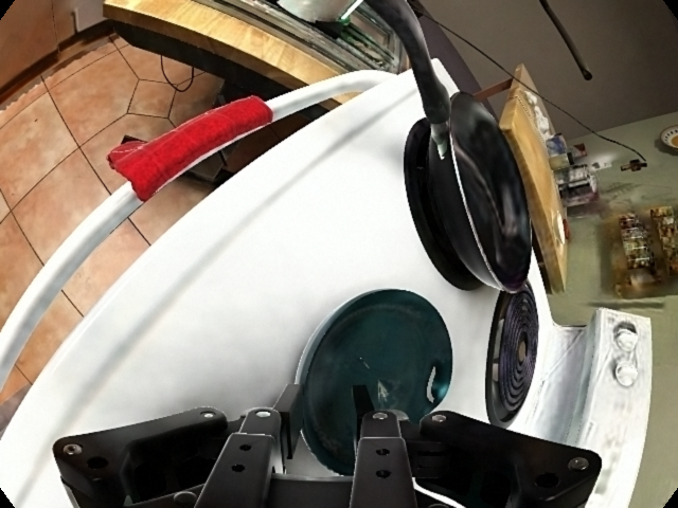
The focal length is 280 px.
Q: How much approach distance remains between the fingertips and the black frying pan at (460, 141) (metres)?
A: Approx. 0.119 metres.
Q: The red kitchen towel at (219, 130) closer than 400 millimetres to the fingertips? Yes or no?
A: Yes
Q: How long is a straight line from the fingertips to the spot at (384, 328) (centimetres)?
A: Approximately 7.4 centimetres.
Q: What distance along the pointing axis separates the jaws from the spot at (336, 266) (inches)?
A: Approximately 1.6 inches.
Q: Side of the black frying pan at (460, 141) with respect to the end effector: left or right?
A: Right, I think.
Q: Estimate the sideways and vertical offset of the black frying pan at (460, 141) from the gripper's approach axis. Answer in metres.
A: The gripper should go 0.136 metres to the right and 0.211 metres up.
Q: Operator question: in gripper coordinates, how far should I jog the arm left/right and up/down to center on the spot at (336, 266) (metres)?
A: In the gripper frame, pointing the fingers straight at the spot at (336, 266) calls for a shift of 0.004 metres to the right and 0.071 metres up.
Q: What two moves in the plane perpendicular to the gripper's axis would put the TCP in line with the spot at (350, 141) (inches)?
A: In the end effector's frame, pointing the fingers straight at the spot at (350, 141) calls for a shift of 0.5 inches to the right and 6.3 inches up.
